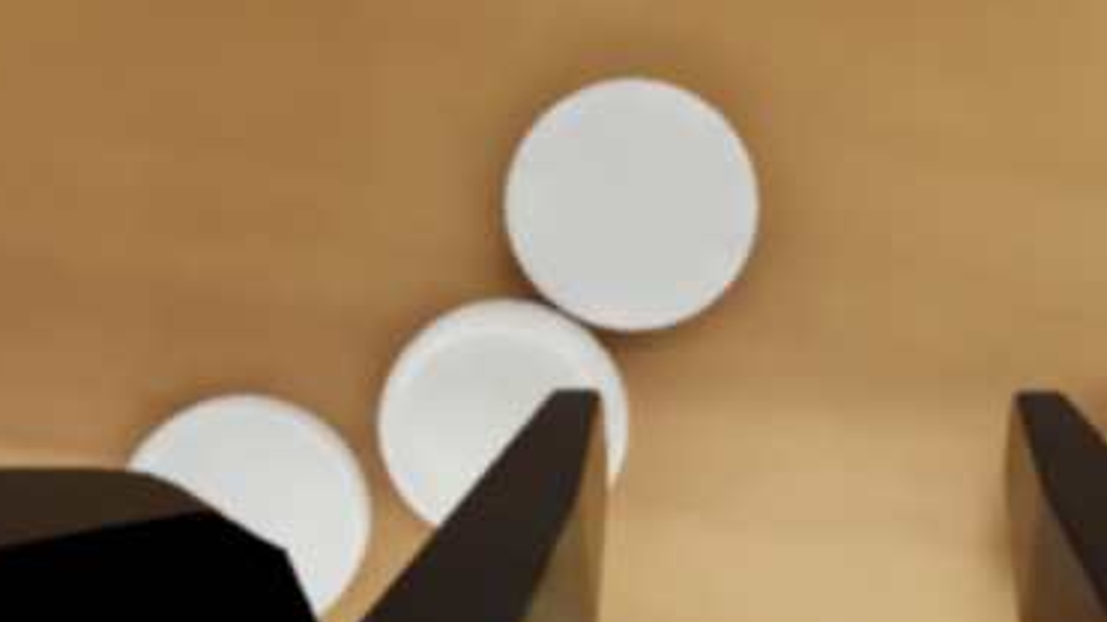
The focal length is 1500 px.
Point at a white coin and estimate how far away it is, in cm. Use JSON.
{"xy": [653, 171], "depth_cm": 16.8}
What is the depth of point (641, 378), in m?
0.175
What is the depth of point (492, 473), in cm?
11.2
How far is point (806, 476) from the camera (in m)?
0.177
